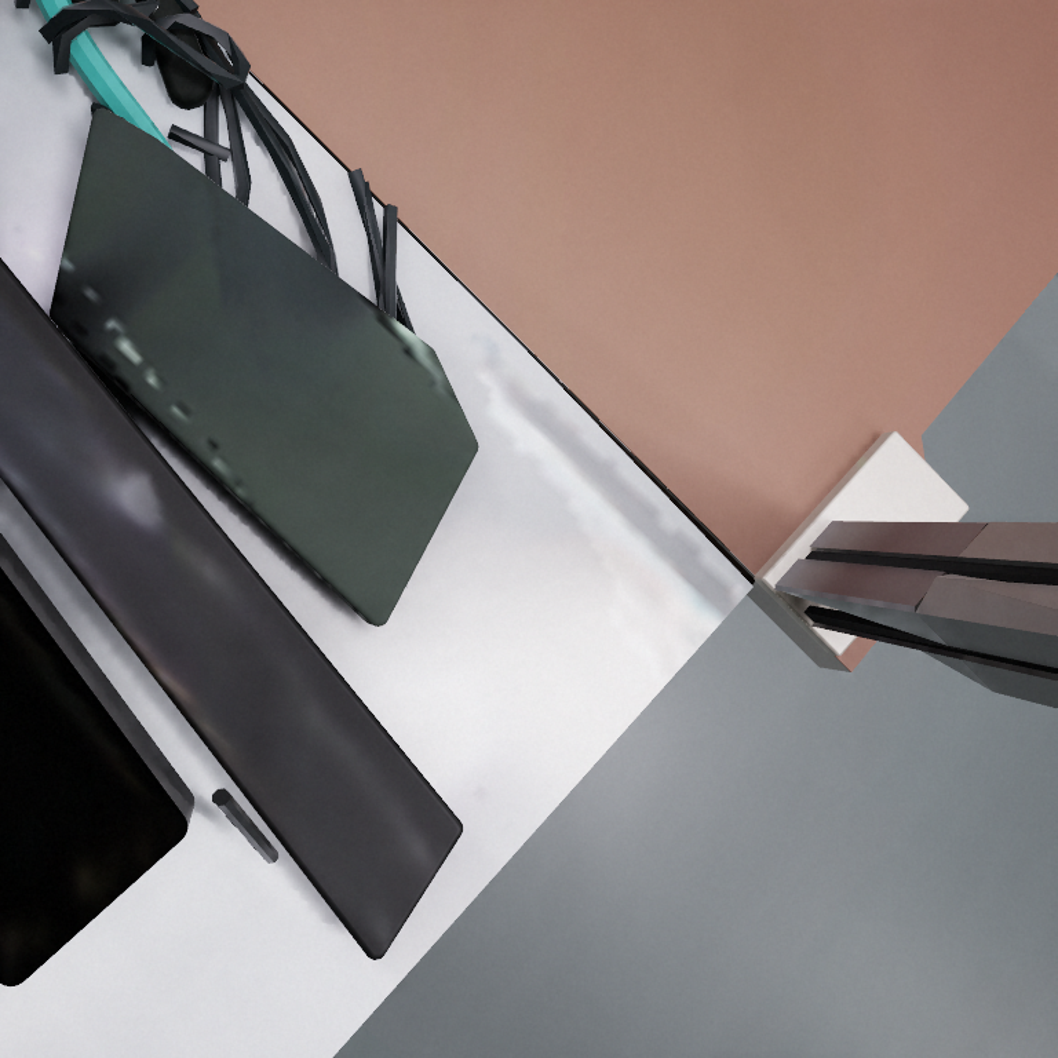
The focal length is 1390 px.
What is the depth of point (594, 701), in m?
0.577
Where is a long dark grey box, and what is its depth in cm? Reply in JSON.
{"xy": [172, 554], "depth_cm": 50.2}
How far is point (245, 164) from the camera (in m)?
0.551
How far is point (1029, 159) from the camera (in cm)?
62.2
